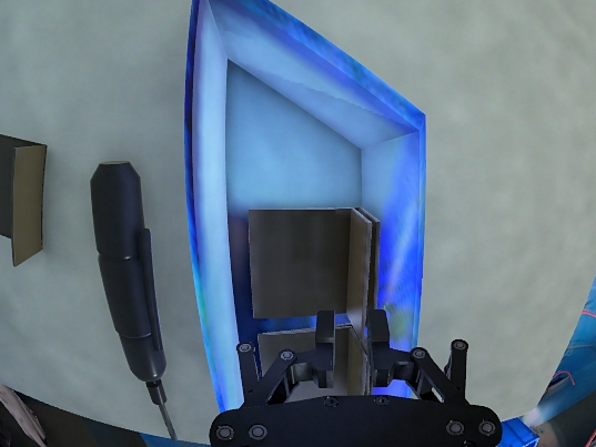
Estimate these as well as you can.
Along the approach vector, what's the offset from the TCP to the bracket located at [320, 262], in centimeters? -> 7.8 centimeters
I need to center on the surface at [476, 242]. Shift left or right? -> Right
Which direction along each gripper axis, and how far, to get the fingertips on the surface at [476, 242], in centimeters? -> Right by 10.8 centimeters, down by 2.1 centimeters and forward by 11.6 centimeters
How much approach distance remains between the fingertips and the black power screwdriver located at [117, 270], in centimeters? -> 2.6 centimeters
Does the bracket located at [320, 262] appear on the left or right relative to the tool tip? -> Left
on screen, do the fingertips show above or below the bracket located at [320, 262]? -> Below
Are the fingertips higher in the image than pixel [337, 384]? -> Yes
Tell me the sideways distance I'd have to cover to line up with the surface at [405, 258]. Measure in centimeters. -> Right by 2.9 centimeters
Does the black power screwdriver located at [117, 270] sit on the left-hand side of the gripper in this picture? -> Yes
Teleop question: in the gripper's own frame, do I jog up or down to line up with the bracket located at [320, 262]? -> Down
